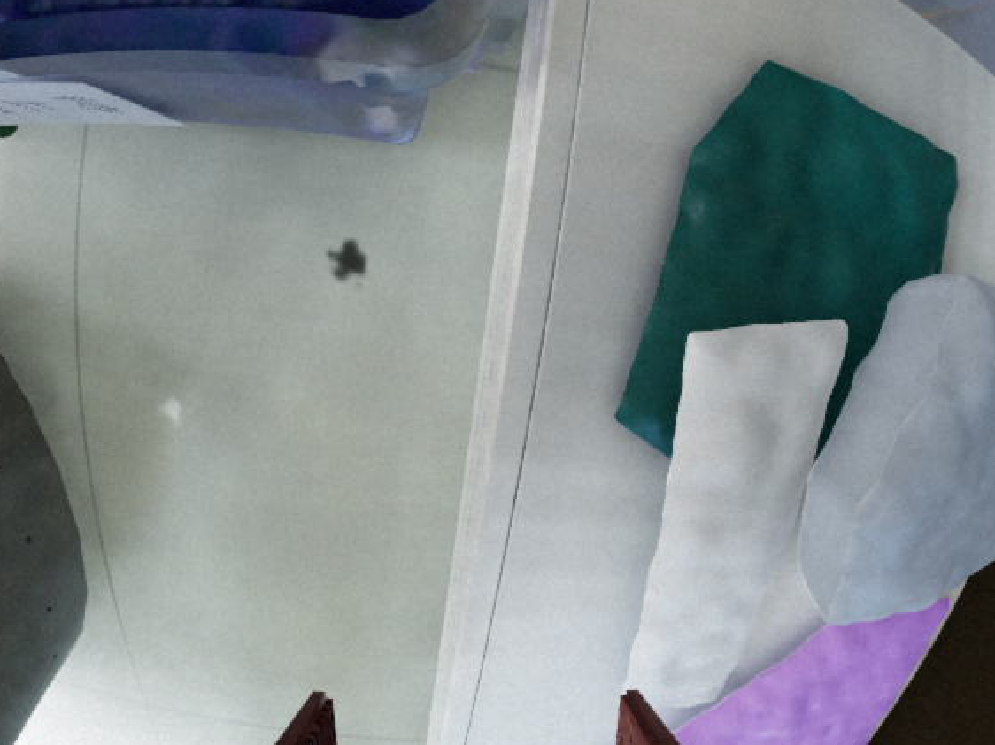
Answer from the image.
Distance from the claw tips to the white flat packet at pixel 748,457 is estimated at 0.127 metres.
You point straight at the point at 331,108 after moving 0.080 metres to the left and 0.271 metres up.
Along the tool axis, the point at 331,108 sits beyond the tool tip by 0.117 metres.
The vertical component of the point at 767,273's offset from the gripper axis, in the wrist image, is 0.150 metres up.
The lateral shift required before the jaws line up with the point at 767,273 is 0.110 metres to the right.
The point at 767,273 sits 0.181 metres from the camera.
